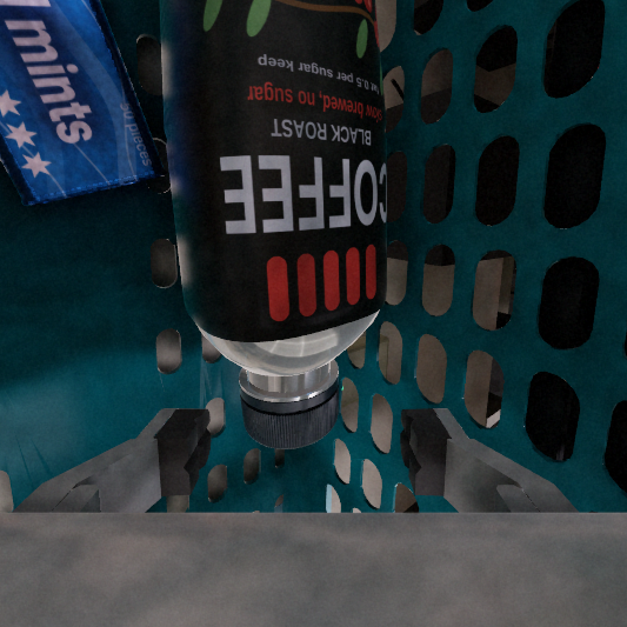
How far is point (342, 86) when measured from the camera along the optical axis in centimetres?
7.3

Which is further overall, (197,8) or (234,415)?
(234,415)

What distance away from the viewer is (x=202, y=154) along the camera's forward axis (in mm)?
72

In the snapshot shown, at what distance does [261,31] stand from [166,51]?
0.034 meters

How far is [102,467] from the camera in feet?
0.278

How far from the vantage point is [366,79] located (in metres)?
0.077

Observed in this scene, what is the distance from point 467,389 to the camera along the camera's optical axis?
12.39 inches

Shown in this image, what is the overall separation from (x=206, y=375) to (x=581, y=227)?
14.7 cm

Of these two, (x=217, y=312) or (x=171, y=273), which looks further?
(x=171, y=273)

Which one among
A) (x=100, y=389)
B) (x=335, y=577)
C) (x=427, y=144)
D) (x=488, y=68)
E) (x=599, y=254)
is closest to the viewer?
(x=335, y=577)

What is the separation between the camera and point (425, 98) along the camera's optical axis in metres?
0.148

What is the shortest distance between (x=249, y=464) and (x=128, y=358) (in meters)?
0.091

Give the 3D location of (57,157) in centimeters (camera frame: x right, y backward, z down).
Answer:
(-7.2, -8.5, -4.6)

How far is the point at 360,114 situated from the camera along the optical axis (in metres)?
0.078

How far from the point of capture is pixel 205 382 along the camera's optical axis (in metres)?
0.151

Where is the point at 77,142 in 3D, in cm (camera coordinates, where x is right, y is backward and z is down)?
(-6.8, -8.6, -5.1)

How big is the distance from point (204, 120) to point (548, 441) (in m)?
0.137
